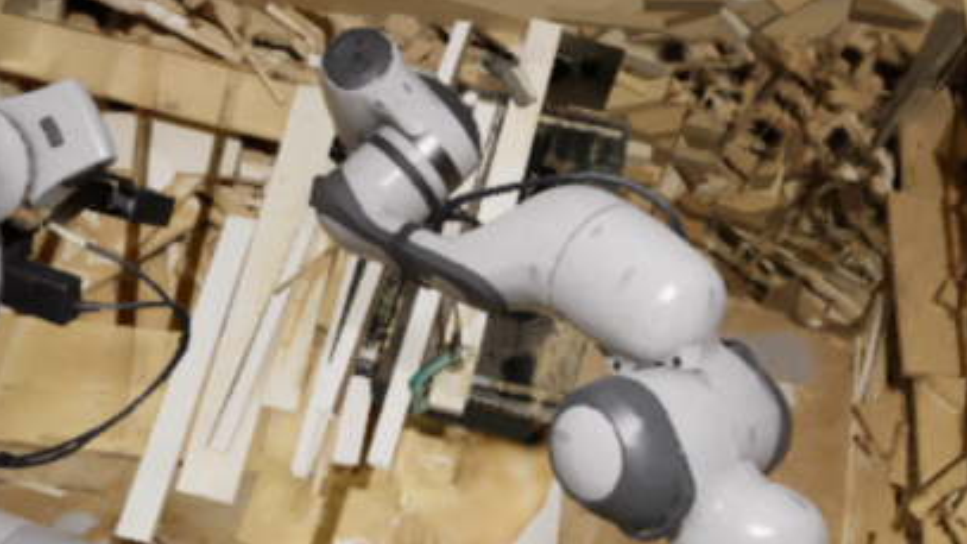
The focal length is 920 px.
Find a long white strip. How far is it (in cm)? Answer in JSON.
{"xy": [345, 348], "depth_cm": 117.8}
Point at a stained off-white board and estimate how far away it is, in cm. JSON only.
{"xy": [295, 352], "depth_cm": 147.7}
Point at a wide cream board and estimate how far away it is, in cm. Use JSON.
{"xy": [203, 471], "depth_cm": 139.5}
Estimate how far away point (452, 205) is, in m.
0.808
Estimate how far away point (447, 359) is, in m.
1.154
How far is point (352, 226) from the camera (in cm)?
86.2
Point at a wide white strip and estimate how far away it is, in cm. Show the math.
Location: (174, 438)
Opposite edges: (133, 538), (239, 218)
Size in pixels = sqrt((239 - 133)^2 + (538 - 218)^2) = 337 px
Physical size: about 55.3 cm
Depth = focal length * physical size / size in pixels = 920 * 55.3 / 337 = 151.0 cm
